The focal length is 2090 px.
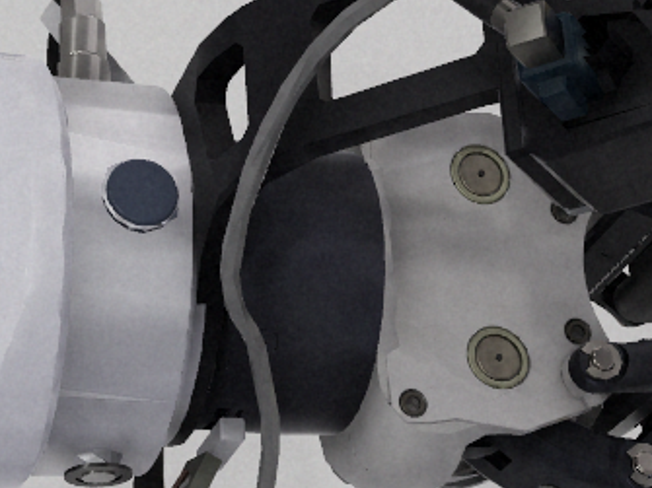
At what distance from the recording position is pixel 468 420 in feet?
1.283

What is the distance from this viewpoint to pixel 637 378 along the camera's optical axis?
39.9cm

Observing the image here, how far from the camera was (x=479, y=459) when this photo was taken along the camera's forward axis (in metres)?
0.414

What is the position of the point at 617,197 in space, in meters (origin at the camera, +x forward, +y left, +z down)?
(0.339, -0.048, -0.008)

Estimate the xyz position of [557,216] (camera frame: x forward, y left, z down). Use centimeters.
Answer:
(41.7, -4.6, -0.5)

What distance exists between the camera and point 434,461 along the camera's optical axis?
0.395 meters

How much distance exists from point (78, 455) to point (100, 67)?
0.081 meters

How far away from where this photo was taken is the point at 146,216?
36.4 centimetres

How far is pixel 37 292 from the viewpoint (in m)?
0.356

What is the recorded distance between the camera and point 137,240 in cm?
36.6

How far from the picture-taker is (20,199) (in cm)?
36.0

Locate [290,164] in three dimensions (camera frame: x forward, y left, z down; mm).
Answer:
(358, 6, -14)

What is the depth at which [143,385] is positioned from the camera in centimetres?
37.0
